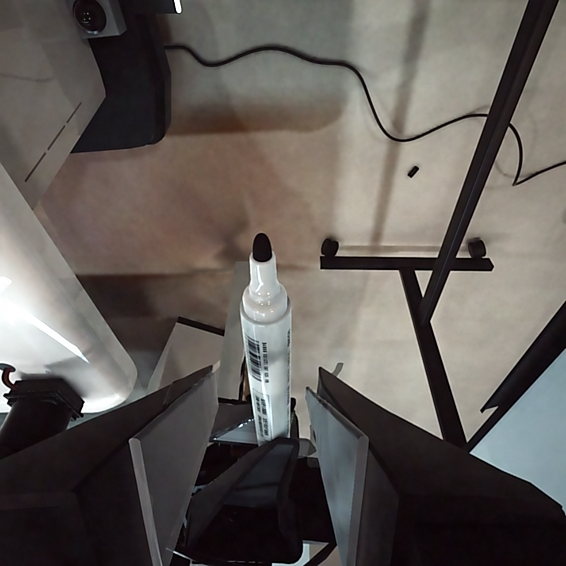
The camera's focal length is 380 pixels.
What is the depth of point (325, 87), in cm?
88.6
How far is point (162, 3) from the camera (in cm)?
67.1
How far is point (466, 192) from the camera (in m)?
0.73
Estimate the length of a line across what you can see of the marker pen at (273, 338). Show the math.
True size ≈ 1.5 cm
Edges: (243, 340), (291, 338)
Size in pixels = sqrt((291 - 243)^2 + (340 - 338)^2) = 48 px
